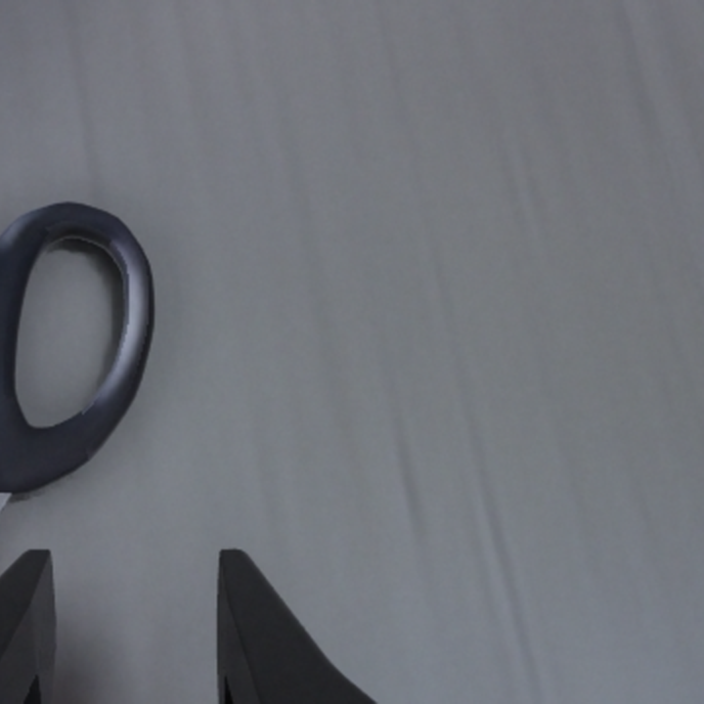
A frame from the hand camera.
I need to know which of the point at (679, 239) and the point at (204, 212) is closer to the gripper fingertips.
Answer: The point at (204, 212)
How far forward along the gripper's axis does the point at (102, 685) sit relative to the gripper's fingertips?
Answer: 1 inch
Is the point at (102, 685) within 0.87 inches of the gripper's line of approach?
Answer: No
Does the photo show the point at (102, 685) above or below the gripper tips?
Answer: Below
